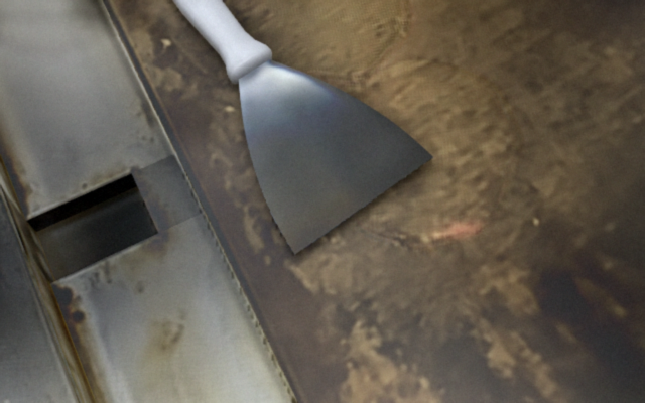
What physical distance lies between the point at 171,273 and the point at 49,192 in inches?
4.17

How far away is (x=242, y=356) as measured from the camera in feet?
1.68

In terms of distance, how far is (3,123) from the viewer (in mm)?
583

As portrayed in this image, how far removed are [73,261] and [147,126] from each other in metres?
0.11

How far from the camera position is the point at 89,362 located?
1.678 ft

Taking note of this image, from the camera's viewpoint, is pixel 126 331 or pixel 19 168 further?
pixel 19 168

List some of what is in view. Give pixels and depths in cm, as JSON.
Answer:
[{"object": "white handled metal spatula", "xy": [310, 178], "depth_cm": 52.3}]

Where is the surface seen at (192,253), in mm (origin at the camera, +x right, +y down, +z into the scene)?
(-85, 34, 539)

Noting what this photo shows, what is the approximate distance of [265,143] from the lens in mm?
533

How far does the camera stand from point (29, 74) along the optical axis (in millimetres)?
600

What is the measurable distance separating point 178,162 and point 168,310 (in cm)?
10.6

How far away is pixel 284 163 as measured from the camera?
0.53 meters

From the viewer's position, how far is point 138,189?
581 mm

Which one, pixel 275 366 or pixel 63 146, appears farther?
pixel 63 146

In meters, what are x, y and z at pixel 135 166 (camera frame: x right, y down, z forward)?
(-0.129, -0.024, 0.566)

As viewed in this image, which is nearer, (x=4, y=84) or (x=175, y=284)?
(x=175, y=284)

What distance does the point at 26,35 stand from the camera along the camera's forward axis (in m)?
0.61

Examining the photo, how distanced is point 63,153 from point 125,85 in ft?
0.22
